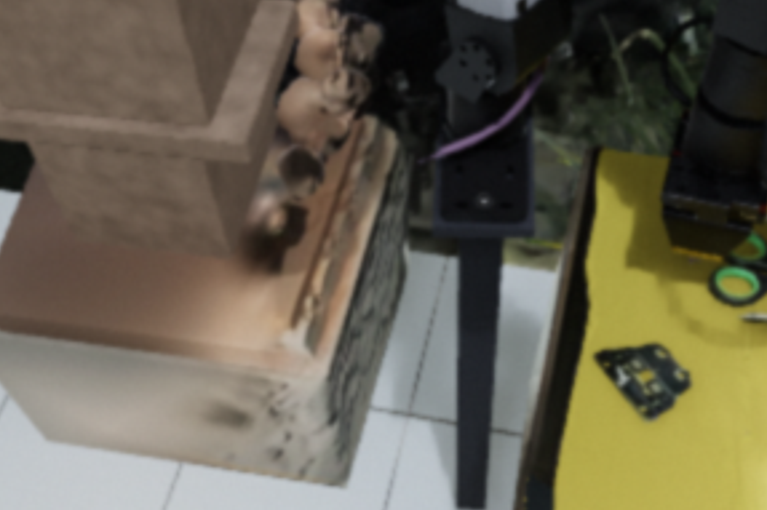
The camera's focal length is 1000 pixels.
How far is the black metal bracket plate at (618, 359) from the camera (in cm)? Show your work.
True span ~ 5.4 cm
Edge pixels: (626, 347), (673, 406)
Span in the image = sqrt((673 - 626)**2 + (406 - 347)**2) = 75 px
Depth = focal length * true span / span in the image = 1000 * 5.4 / 75 = 72.0 cm
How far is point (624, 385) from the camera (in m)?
0.705
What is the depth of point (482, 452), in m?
1.280
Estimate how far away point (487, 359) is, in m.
1.095
